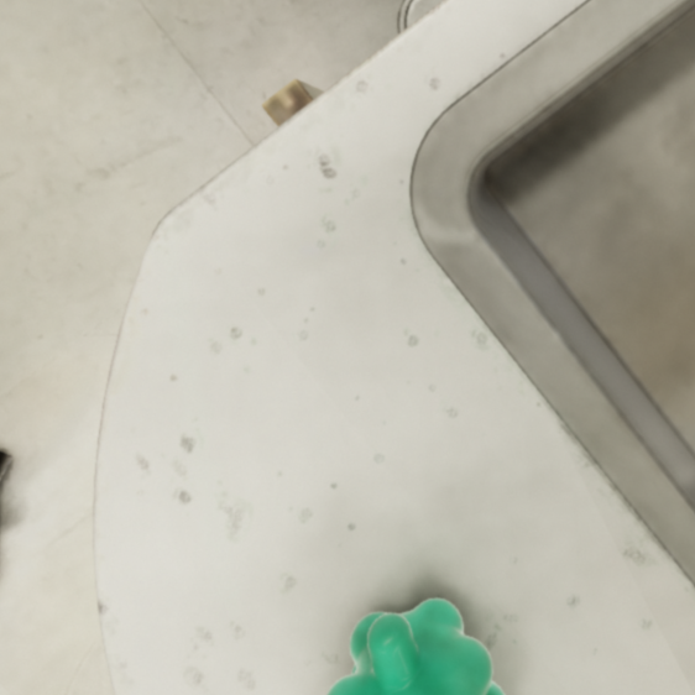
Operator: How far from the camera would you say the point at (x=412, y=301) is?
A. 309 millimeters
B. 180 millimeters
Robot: B
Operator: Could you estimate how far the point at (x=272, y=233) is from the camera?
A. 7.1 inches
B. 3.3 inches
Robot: A
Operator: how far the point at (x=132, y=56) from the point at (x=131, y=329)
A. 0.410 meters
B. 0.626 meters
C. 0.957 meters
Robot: B
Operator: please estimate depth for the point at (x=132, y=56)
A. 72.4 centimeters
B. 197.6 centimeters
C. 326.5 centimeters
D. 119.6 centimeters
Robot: A
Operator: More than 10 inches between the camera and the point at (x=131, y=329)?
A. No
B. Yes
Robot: A
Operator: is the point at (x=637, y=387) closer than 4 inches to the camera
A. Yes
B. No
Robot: B
